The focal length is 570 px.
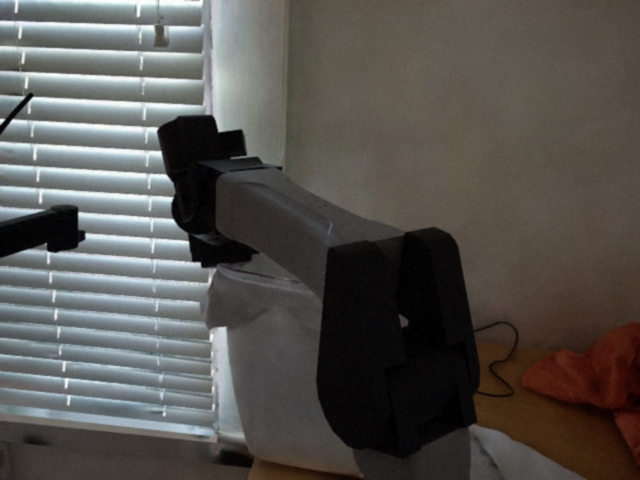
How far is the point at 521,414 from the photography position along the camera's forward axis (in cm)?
94.3

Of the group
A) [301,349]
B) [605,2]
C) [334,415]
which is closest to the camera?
[334,415]

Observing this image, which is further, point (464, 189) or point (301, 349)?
point (464, 189)

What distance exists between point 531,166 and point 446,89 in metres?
0.221

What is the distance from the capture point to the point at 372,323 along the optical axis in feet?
1.090

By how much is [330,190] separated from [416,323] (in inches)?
30.63

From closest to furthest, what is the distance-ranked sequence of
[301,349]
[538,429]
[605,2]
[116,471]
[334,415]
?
[334,415] < [301,349] < [538,429] < [605,2] < [116,471]

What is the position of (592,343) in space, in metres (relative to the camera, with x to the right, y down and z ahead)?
(0.569, 0.216, 1.196)

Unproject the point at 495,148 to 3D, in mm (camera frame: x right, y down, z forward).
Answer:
(333, -174, 1088)

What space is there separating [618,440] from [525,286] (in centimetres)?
35.7

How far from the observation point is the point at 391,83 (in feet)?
3.504

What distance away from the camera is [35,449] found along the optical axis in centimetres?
143.6

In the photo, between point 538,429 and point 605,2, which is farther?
point 605,2

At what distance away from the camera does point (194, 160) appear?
56.1cm

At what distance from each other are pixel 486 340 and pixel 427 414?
911 mm

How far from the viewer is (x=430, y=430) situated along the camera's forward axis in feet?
1.222

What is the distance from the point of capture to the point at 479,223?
1138mm

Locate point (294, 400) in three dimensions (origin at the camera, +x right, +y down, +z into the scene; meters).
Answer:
(-0.032, 0.203, 0.724)

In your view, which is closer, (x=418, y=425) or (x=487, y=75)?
(x=418, y=425)

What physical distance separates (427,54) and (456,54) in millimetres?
52

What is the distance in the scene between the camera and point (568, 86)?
1.040 metres

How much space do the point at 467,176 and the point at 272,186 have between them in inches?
28.71

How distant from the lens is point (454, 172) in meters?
1.110
